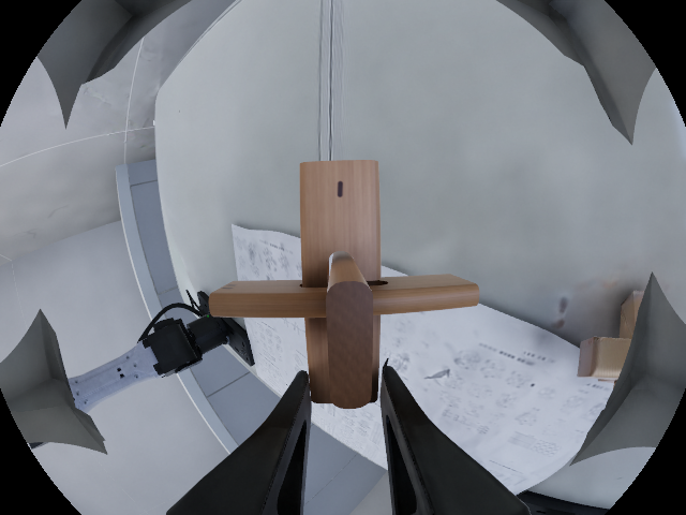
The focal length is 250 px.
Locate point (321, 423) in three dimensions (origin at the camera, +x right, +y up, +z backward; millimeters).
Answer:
(-32, -240, -311)

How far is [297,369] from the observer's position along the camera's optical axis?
0.30 m

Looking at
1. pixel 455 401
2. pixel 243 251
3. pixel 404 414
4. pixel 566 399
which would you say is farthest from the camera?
pixel 243 251

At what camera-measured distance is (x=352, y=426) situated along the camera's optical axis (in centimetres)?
26.7

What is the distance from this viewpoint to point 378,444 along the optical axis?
24.9cm

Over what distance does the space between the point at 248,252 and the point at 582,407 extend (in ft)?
1.15

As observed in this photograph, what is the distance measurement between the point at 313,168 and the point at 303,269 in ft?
0.11

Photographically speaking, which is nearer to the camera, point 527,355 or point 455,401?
point 527,355

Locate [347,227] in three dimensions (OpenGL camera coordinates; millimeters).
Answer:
(2, 10, -83)

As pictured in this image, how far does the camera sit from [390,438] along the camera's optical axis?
0.242 feet

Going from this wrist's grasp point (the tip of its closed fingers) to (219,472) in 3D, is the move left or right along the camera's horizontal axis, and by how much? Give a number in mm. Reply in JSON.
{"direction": "left", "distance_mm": 29}

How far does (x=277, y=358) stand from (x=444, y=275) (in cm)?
29.7

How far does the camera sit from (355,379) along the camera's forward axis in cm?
4.6

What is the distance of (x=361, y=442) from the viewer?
0.27m

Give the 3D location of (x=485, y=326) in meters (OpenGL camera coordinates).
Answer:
(0.086, -0.042, -0.133)

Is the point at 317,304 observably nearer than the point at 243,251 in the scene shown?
Yes

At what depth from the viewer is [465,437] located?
0.541ft

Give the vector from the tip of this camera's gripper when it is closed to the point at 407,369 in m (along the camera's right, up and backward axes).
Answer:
(0.051, -0.041, -0.089)

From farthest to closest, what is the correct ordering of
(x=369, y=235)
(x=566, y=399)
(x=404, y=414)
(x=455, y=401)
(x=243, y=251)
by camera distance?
(x=243, y=251) > (x=455, y=401) > (x=566, y=399) > (x=369, y=235) > (x=404, y=414)

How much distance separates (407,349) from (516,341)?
81mm

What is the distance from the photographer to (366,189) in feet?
0.27

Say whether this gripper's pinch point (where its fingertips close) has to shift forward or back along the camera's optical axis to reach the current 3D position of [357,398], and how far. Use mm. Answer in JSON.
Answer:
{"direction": "back", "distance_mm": 49}

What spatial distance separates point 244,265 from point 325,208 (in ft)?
0.80

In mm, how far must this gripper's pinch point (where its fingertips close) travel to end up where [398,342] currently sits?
97

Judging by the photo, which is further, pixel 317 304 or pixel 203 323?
pixel 203 323

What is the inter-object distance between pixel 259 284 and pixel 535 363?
0.16m

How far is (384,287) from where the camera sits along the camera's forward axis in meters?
0.08
